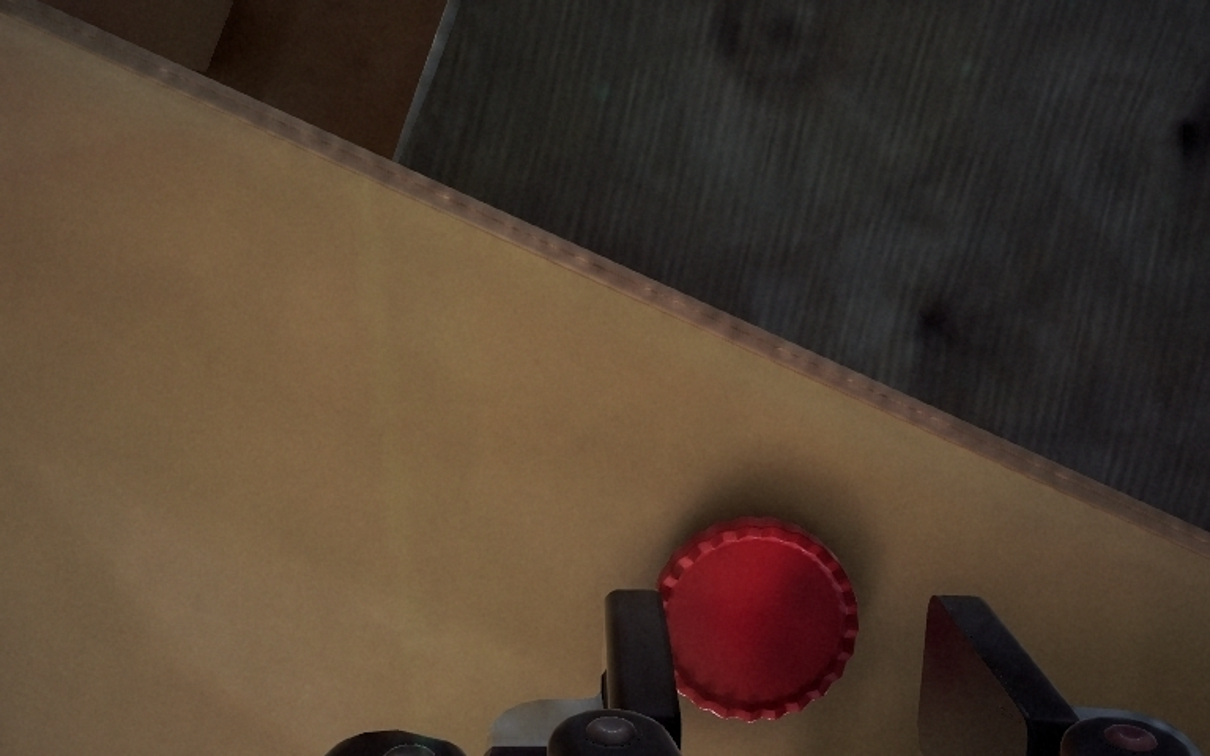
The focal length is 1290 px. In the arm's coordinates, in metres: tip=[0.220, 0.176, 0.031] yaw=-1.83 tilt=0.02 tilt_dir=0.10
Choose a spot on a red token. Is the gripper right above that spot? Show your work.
Red token: pixel (730, 586)
Going straight down, the gripper lands at: (755, 571)
Error right in the picture ≈ -0.003 m
Error up in the picture ≈ -0.003 m
Picture right, in the arm's axes = (cos(yaw), sin(yaw)) = (cos(-1.83), sin(-1.83)) = (-0.256, -0.967)
Picture up, in the arm's axes = (-sin(yaw), cos(yaw)) = (0.967, -0.256)
Move = error right · picture right + error up · picture up = -0.003 · (-0.256, -0.967) + (-0.003) · (0.967, -0.256) = (-0.002, 0.004) m
Target = tip + move = (0.220, 0.176) + (-0.002, 0.004) = (0.218, 0.180) m
Distance to move = √((-0.002)² + 0.004²) = 0.004 m
Lined up (within 0.02 m)? 0.004 < 0.02, so yes
